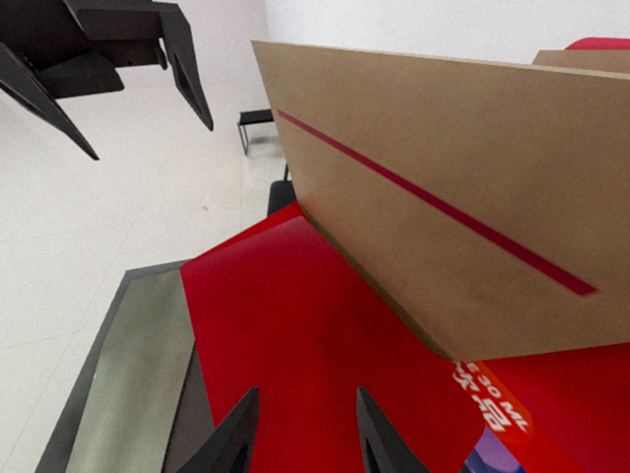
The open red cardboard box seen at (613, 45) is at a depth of 14.0 cm.
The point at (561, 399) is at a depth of 8.7 cm.
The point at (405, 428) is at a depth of 11.3 cm.
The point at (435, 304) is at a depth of 11.8 cm.
